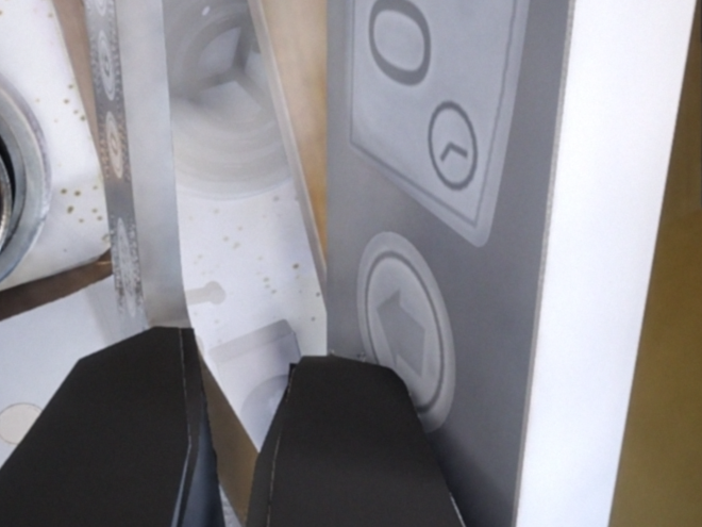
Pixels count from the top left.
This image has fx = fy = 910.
Checking the spot at pixel (87, 347) against the spot at pixel (419, 200), the one with less depth is the spot at pixel (419, 200).
The depth of the spot at pixel (428, 327) is 71 mm.
Measured point to point, the spot at pixel (18, 72) and the spot at pixel (501, 298) are 404 mm apart.
Of the spot at pixel (645, 400) and the spot at pixel (18, 72), the more remote from the camera is the spot at pixel (18, 72).
In this photo, of the spot at pixel (501, 298) and the spot at pixel (145, 186), the one closer to the camera is the spot at pixel (501, 298).
Measured in 3D, the distance from the spot at pixel (428, 327) to the spot at pixel (645, 400) is 171 mm.
